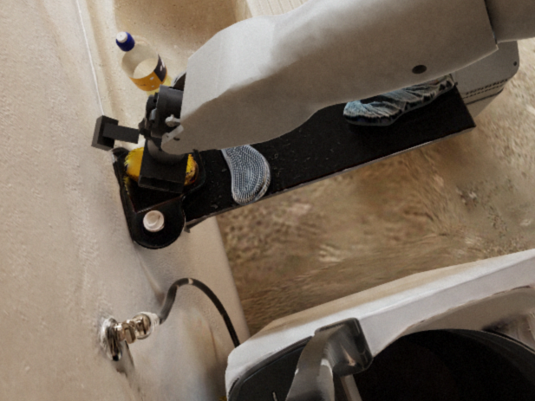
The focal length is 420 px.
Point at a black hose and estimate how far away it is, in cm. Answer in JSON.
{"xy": [169, 299], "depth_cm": 71.0}
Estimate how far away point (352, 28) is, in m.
0.31
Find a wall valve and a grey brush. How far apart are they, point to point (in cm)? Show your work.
Wall valve: pixel (120, 330), depth ~ 50.3 cm
Grey brush: pixel (246, 165), depth ~ 69.3 cm
Difference in the image plane ~ 26.4 cm
Depth difference = 69.3 - 50.3 = 19.0 cm
Straight-line distance = sqrt(difference in the image plane**2 + depth difference**2) = sqrt(26.4**2 + 19.0**2) = 32.5 cm
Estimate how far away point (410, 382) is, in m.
1.06
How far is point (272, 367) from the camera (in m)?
0.55
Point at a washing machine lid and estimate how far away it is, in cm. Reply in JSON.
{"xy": [314, 391], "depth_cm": 27.7}
